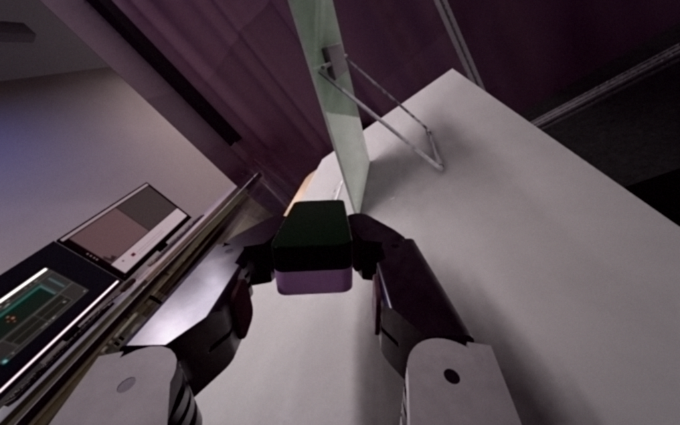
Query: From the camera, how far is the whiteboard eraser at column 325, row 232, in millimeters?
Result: around 156 millimeters
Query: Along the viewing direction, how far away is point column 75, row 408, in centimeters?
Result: around 7.4 centimeters
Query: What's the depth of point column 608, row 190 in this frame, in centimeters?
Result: around 17.6 centimeters
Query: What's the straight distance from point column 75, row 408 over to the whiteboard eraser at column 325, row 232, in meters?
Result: around 0.119 meters
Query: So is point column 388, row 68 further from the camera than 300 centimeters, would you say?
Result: no
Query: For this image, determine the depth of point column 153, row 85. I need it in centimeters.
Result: around 132.3 centimeters
